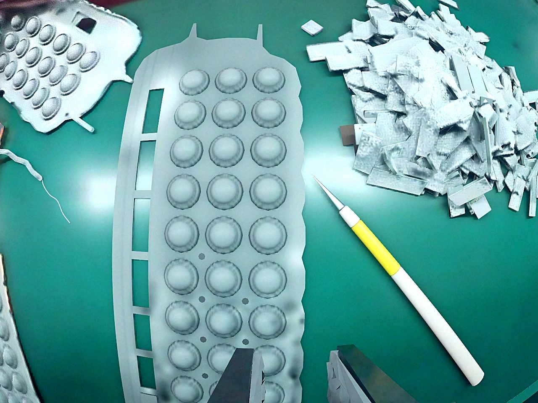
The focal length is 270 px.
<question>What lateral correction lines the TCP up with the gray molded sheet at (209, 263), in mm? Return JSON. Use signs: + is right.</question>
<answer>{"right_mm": -38}</answer>
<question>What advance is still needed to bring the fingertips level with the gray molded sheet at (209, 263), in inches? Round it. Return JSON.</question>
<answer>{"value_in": 3}</answer>
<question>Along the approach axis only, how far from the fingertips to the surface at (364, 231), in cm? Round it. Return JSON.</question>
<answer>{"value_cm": 7}</answer>
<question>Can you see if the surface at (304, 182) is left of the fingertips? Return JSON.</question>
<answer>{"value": false}</answer>
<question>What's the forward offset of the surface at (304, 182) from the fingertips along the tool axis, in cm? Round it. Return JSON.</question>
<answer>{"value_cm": 8}</answer>
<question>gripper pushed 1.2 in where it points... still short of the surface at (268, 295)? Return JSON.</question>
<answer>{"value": true}</answer>
